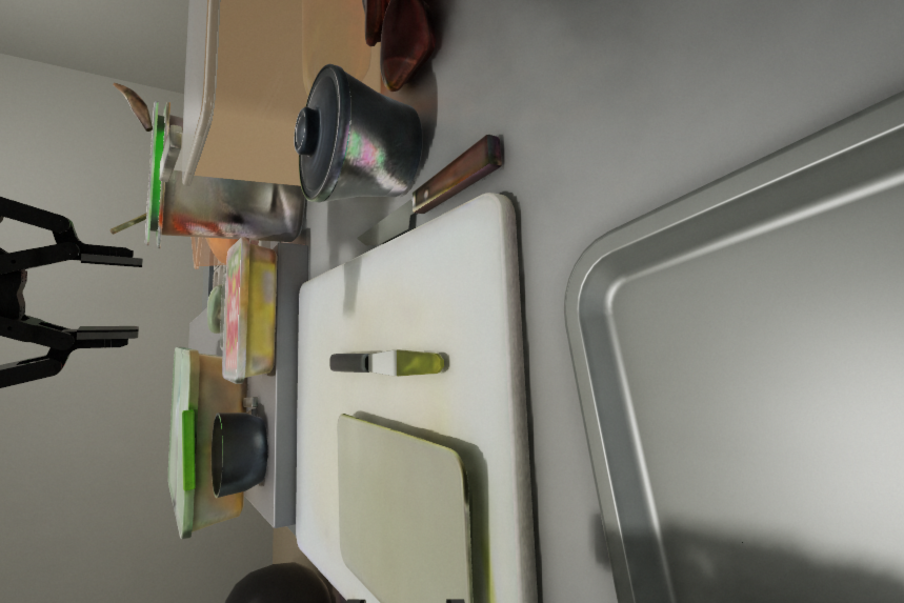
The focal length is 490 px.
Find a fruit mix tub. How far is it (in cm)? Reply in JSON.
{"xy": [256, 325], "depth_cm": 59.2}
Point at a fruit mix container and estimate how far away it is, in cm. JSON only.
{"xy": [238, 326], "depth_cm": 57.8}
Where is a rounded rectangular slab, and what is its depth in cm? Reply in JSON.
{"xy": [396, 471], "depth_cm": 34.1}
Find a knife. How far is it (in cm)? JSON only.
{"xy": [443, 186], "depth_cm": 33.9}
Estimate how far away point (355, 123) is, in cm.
34.5
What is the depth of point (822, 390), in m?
0.154
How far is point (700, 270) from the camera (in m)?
0.189
